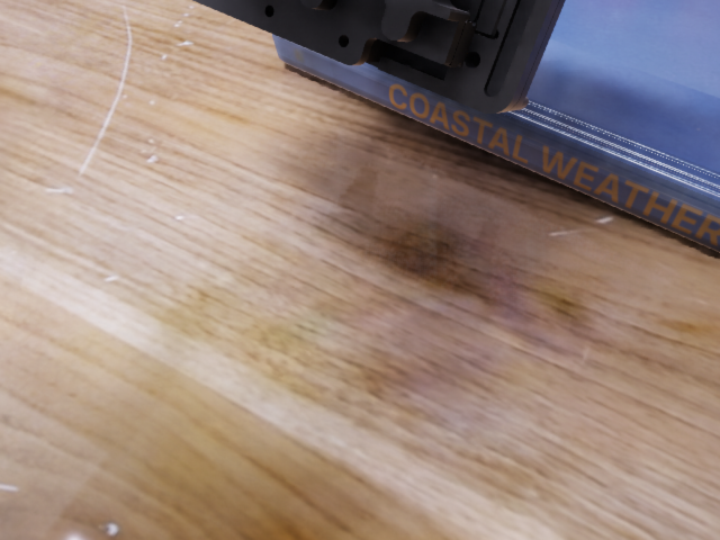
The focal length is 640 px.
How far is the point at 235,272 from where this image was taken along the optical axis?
21.4cm

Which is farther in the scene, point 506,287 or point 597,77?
point 597,77

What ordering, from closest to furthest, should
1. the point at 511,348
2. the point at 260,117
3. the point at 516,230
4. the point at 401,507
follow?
the point at 401,507 < the point at 511,348 < the point at 516,230 < the point at 260,117

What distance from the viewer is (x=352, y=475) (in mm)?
172

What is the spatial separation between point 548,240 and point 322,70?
4.52 inches

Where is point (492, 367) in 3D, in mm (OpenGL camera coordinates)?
(39, -29, -190)

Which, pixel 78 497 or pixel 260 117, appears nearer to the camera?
pixel 78 497

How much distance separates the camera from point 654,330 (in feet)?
0.640

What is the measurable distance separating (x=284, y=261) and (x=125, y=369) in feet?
0.196

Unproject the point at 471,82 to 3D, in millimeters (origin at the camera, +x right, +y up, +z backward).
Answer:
(23, 39, -135)

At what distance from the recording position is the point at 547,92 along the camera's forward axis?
0.744 feet

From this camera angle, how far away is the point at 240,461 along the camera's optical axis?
0.577ft

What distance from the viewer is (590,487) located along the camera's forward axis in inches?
6.62

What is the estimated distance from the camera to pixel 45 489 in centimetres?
17.3

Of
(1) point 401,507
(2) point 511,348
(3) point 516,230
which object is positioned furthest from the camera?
(3) point 516,230

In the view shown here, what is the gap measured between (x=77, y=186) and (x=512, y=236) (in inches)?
6.29

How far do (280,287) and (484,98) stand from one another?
0.100 metres

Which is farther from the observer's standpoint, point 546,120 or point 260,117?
point 260,117

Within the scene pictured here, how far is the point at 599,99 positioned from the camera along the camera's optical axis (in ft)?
0.734

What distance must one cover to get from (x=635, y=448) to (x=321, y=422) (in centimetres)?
8.6

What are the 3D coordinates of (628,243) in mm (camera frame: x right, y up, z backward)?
(89, 9, -215)

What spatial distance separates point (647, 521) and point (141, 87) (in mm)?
244

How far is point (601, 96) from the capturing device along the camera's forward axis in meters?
0.225
